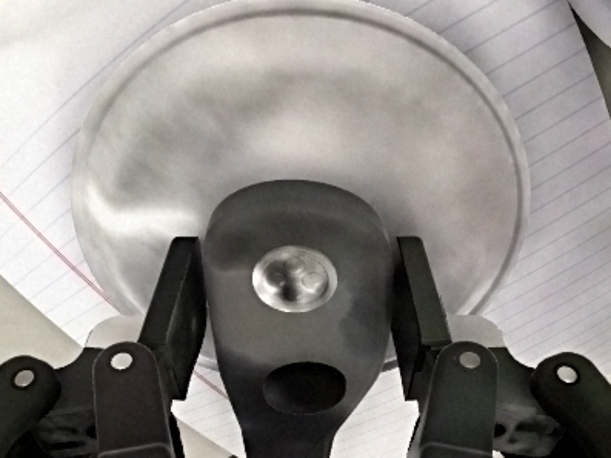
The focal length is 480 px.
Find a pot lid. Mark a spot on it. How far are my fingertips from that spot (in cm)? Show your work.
Where the fingertips would meet: pixel (298, 261), depth ~ 12.8 cm
Pot lid: pixel (220, 128), depth ~ 10.6 cm
Ahead = object depth - fingertip depth = 10.6 - 12.8 = -2.2 cm
Right of the fingertips ~ -1.7 cm
Down from the fingertips ~ -3.2 cm
Straight-line distance = sqrt(ahead**2 + right**2 + down**2) = sqrt((-2.2)**2 + (-1.7)**2 + (-3.2)**2) = 4.2 cm
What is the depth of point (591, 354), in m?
0.189
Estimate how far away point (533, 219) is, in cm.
15.0
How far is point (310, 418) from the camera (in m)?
0.145
